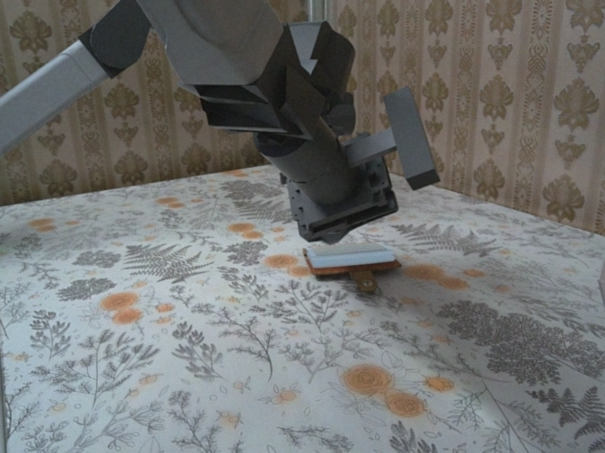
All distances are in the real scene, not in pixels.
The spot at (393,58) lies at a distance from the spot at (426,327) of about 71.4 centimetres.
Measured from the camera, the brown card holder at (348,262) is 61.8 centimetres away.
The distance from the spot at (312,350) to the brown card holder at (348,262) is 16.9 centimetres.
The spot at (312,350) is at a depth of 46.9 centimetres.
